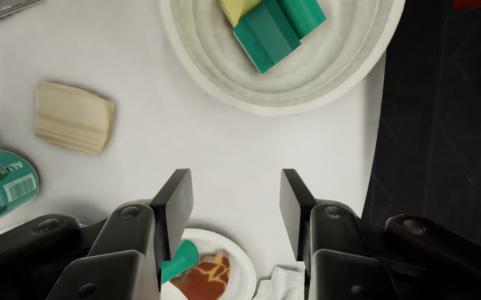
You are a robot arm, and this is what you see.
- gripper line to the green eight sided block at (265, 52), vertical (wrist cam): 2.8 inches up
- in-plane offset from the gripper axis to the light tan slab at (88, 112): 5.7 inches to the left / 0.9 inches up
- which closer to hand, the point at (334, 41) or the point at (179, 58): the point at (179, 58)
